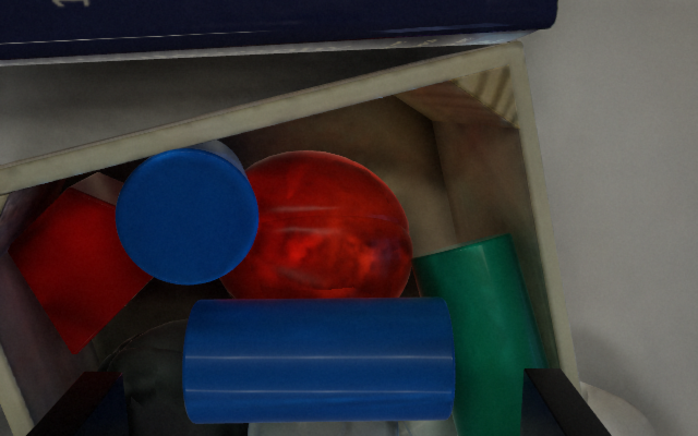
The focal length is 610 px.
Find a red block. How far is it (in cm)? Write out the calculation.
Location: (67, 239)
Edges: (42, 212), (130, 300)
Apparent size = sqrt((130 - 42)**2 + (300 - 212)**2) = 124 px
Real size ~ 2.9 cm
Distance = focal length * real size / apparent size = 610 * 2.9 / 124 = 14.3 cm
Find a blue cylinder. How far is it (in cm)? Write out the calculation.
Location: (226, 343)
Edges: (182, 361), (454, 358)
Apparent size = sqrt((454 - 182)**2 + (361 - 358)**2) = 272 px
Real size ~ 6.0 cm
Distance = focal length * real size / apparent size = 610 * 6.0 / 272 = 13.5 cm
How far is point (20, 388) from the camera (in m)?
0.13
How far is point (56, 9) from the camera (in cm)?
13.5
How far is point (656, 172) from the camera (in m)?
0.23
